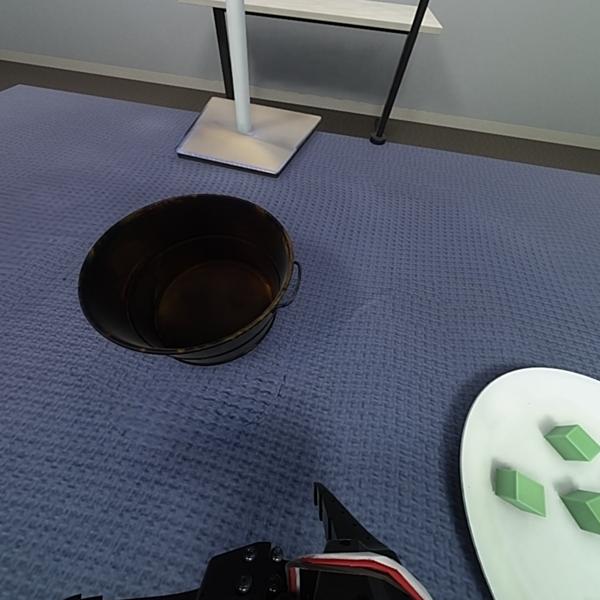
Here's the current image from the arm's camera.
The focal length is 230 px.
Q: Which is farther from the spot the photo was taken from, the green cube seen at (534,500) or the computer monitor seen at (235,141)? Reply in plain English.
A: Of the green cube seen at (534,500) and the computer monitor seen at (235,141), the more remote from the camera is the computer monitor.
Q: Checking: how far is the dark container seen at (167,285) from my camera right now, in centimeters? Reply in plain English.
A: Relative to the camera, the dark container seen at (167,285) sits at a depth of 27.1 centimeters.
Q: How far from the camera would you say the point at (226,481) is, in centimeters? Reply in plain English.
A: The point at (226,481) sits 18.6 centimeters from the camera.
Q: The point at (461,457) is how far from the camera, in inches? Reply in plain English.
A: The camera is separated from the point at (461,457) by 7.7 inches.
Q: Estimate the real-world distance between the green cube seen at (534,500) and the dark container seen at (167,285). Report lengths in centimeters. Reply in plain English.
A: The Euclidean distance from the green cube seen at (534,500) to the dark container seen at (167,285) measures 38.7 centimeters.
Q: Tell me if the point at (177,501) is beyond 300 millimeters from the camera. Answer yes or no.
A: No
